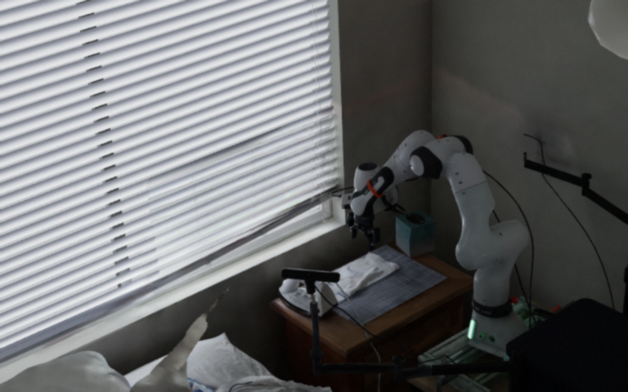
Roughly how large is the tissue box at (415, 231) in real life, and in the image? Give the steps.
Real span ≈ 17.9 cm
Edges: (415, 210), (415, 256)
Apparent span = 256 - 210 = 46 px
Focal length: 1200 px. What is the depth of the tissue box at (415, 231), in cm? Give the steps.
Depth = focal length * real span / apparent span = 1200 * 17.9 / 46 = 467.0 cm
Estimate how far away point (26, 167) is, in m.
3.656
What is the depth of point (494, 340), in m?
3.803
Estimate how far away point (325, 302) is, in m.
4.231
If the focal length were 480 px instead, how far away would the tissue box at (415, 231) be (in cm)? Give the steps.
Depth = focal length * real span / apparent span = 480 * 17.9 / 46 = 186.8 cm
